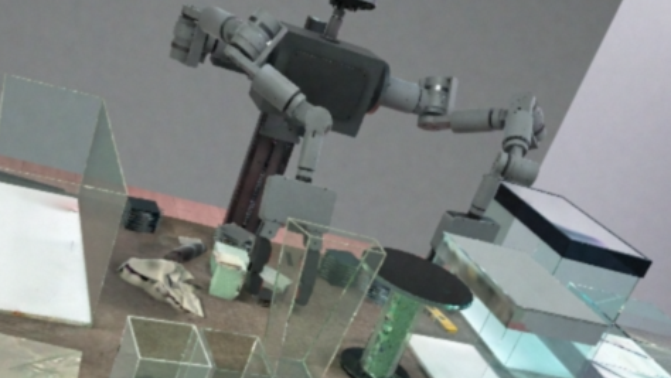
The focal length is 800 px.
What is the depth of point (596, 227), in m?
2.178
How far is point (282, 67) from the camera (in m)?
2.290
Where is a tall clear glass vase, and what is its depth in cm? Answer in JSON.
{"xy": [327, 307], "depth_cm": 162.4}
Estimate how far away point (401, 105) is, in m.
2.454
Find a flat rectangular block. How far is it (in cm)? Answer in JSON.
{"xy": [26, 375], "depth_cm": 136.9}
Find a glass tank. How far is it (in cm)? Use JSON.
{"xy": [33, 191], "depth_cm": 147.9}
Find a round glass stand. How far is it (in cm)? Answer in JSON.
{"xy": [394, 323], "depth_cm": 176.6}
